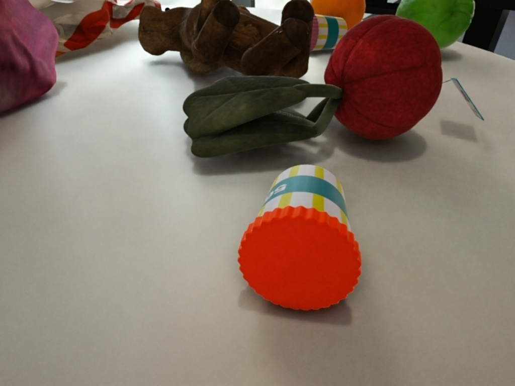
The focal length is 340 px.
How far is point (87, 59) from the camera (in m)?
0.41
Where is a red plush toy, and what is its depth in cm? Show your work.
Pixel: (373, 81)
Opposite edges: (185, 114), (441, 66)
Size in the image = sqrt((441 - 185)^2 + (114 - 66)^2) = 260 px
Real size: about 15.4 cm
Distance = focal length * real size / size in the image = 340 * 15.4 / 260 = 20.1 cm
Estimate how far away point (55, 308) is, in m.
0.14
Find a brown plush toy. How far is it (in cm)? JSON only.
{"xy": [255, 41], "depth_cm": 30.6}
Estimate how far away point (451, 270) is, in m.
0.15
